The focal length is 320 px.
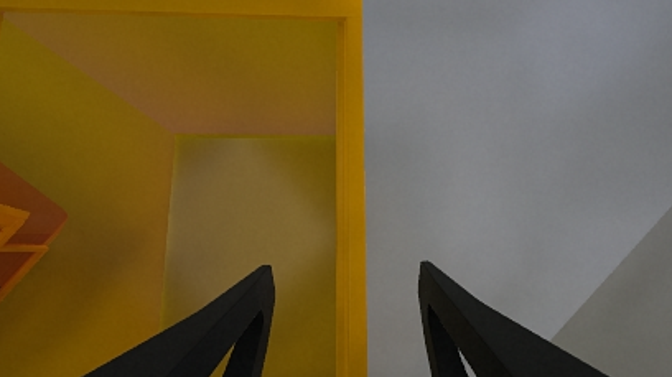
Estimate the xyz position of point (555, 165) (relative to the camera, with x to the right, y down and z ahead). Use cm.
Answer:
(17.9, -1.9, 23.3)

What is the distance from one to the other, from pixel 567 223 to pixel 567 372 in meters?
0.230

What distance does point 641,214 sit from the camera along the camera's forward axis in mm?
219

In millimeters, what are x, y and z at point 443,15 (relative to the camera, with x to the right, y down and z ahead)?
(95, -148, 267)

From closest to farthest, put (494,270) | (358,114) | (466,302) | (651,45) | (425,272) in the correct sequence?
(466,302)
(425,272)
(358,114)
(494,270)
(651,45)

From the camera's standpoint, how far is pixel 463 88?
0.827 ft

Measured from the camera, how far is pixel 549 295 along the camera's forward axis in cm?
21.3

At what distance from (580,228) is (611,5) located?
20.7 centimetres

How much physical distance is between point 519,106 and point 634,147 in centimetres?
10.2

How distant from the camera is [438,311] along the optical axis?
83 mm

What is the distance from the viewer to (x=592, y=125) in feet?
0.776

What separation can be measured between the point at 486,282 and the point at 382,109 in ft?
0.512

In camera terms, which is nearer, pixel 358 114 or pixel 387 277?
pixel 358 114

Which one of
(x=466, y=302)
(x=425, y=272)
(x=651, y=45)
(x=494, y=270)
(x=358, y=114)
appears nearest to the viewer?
(x=466, y=302)

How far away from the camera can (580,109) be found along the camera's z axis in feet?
0.788

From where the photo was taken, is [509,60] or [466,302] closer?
[466,302]

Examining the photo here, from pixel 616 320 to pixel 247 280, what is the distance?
1255 millimetres

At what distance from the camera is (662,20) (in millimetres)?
250

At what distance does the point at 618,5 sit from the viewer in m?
0.256

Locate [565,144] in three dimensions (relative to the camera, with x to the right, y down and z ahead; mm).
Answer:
(190, -36, 235)

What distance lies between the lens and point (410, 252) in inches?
9.01

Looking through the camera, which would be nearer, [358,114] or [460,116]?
[358,114]

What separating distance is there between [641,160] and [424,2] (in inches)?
8.87
